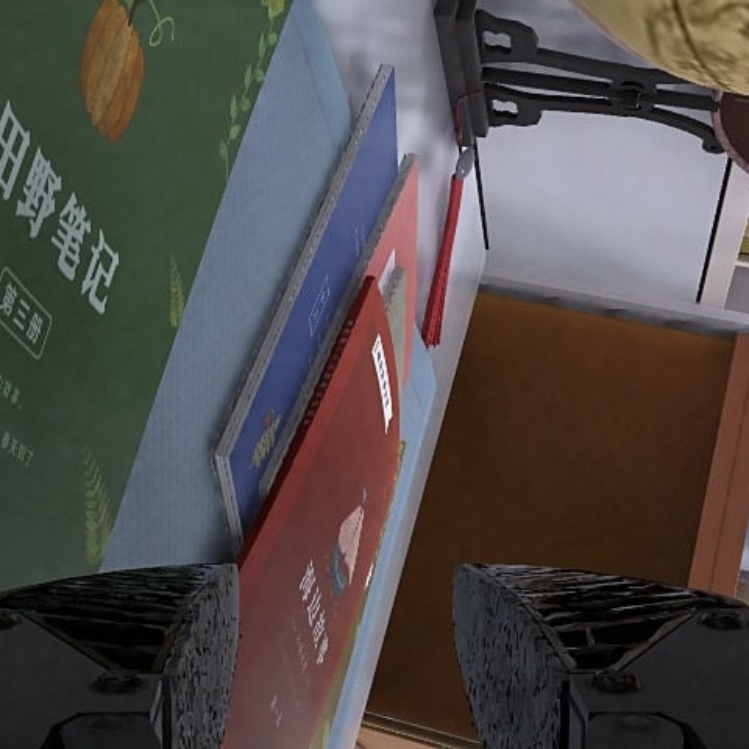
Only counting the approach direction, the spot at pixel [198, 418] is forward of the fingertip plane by 27.6 cm.
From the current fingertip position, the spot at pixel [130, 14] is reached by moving 4.5 cm left, 9.8 cm up and 11.5 cm forward.
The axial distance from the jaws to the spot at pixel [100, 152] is 11.1 cm.
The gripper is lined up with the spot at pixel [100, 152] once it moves 5.2 cm left and 6.8 cm up.
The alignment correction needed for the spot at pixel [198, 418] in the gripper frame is 4.4 cm left and 2.0 cm down.
